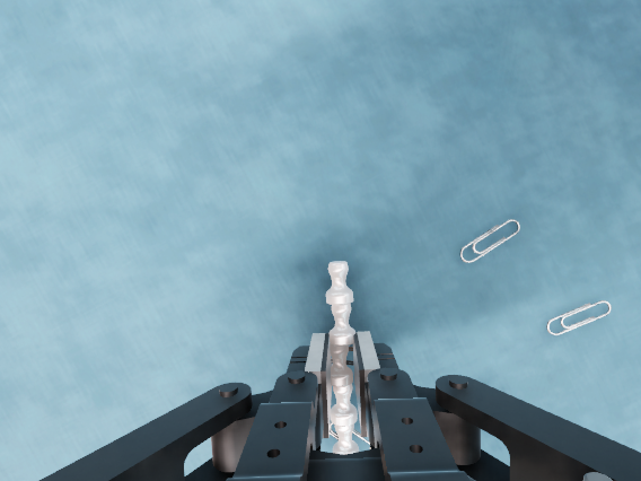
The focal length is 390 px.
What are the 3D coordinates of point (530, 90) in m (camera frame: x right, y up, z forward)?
(0.088, 0.062, 0.159)

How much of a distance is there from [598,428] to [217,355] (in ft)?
0.57

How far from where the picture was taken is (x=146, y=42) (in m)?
0.17

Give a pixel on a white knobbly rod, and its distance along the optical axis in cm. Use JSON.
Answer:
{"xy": [337, 349], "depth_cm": 14.7}

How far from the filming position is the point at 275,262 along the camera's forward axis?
0.17 metres

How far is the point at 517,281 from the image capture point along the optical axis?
0.541 feet

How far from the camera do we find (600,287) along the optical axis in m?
0.16

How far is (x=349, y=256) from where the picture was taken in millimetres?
168

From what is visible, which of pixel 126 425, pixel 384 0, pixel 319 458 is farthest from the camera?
pixel 126 425

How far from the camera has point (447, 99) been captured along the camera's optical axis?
6.34 inches

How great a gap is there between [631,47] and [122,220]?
227 mm

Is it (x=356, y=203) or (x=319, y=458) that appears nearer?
(x=319, y=458)

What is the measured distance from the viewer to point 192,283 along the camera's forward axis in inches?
6.81

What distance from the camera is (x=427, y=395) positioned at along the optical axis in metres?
0.11

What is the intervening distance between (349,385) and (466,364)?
5.7 centimetres

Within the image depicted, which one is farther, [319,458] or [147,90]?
[147,90]

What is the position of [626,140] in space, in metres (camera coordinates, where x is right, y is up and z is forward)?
(0.128, 0.042, 0.158)

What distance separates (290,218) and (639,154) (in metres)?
0.15
